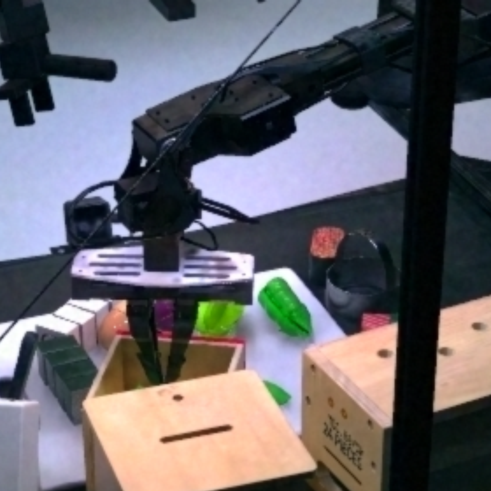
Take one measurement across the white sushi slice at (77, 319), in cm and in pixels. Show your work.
True size ≈ 4.4 cm
Opposite edges: (65, 305), (96, 339)
Size in the image = √((96 - 65)² + (339 - 305)²) = 46 px
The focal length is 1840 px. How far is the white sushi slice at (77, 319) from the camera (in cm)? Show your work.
Distance = focal length · true size / size in the image = 1840 · 4.4 / 46 = 176.0 cm
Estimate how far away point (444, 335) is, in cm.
153.7
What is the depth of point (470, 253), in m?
1.912
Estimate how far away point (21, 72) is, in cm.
200.6
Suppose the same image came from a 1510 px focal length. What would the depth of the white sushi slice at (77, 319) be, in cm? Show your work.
Distance = focal length · true size / size in the image = 1510 · 4.4 / 46 = 144.4 cm
